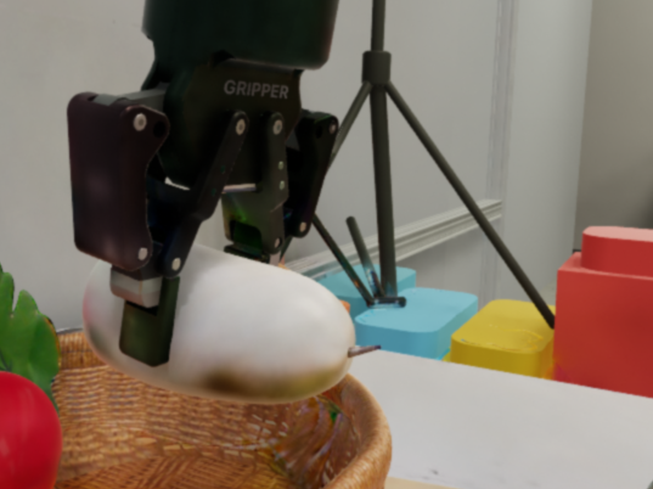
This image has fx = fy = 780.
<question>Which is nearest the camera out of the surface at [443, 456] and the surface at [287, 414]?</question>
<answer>surface at [287, 414]</answer>
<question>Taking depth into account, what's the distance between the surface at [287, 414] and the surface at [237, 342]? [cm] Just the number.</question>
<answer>16.9</answer>
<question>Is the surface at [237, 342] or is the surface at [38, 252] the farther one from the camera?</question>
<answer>surface at [38, 252]</answer>
